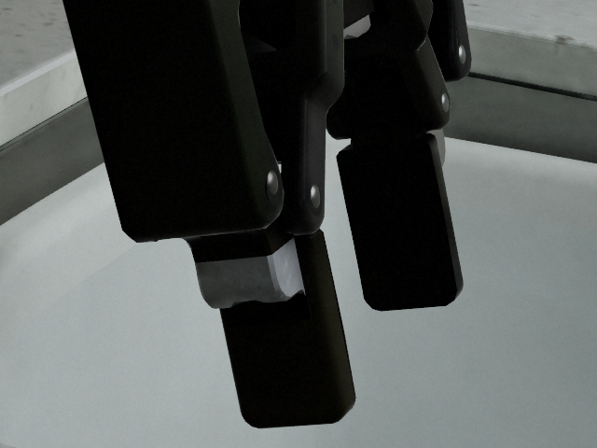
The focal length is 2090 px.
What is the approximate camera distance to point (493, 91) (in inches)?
28.74

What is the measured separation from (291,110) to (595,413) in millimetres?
366

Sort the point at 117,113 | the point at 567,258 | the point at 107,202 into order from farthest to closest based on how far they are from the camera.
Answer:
the point at 567,258, the point at 107,202, the point at 117,113

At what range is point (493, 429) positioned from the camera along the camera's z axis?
734 millimetres

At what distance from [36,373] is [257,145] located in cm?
23.1

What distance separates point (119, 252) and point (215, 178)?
0.259 metres

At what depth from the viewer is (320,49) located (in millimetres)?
384

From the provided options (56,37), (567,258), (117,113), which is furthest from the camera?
(567,258)

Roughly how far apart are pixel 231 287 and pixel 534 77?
36.0 cm

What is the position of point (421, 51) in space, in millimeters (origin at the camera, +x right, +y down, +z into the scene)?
(26, -37, 444)

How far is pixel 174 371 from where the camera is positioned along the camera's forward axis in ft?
2.229

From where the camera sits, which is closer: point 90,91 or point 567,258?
point 90,91

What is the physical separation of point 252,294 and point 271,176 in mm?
27

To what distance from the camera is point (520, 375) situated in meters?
0.727

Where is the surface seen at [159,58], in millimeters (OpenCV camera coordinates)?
(-23, -28, 355)

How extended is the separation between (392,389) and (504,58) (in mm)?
123

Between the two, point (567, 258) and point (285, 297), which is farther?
point (567, 258)

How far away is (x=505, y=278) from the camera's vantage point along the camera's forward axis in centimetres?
72.1

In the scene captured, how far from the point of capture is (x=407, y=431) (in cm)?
74.3

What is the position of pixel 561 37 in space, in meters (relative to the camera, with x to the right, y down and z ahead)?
(0.090, -0.064, 0.719)

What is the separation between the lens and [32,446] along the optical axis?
0.584 metres

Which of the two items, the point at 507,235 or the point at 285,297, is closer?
the point at 285,297

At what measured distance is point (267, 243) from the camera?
37.6cm
